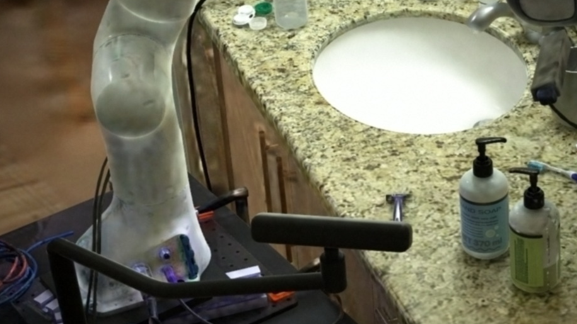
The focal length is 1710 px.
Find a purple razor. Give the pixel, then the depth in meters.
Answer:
(406, 197), 2.532 meters

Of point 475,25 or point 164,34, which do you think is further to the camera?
point 475,25

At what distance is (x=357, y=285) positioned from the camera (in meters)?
2.648

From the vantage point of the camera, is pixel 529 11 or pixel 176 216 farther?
pixel 176 216

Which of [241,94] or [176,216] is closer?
[176,216]

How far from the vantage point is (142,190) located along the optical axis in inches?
95.28

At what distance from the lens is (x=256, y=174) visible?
3.139 metres

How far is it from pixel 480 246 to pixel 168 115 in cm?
47.0

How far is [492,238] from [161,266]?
48.1 cm

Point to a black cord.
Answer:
(188, 39)

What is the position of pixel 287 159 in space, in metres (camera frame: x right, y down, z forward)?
(-0.002, -0.004, 2.888)

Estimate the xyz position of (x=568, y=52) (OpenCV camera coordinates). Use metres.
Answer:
(0.365, -0.143, 2.226)

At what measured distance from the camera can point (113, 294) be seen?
2465 millimetres

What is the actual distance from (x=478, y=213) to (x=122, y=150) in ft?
1.644

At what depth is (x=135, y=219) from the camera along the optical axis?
8.025ft

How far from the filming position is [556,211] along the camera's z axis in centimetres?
227.3

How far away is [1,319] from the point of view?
2.529m

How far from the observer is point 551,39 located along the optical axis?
2237 mm

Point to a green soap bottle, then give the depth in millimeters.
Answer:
(531,253), 2278 millimeters

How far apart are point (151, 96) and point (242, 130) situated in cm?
90.6

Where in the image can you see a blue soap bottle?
[483, 219]
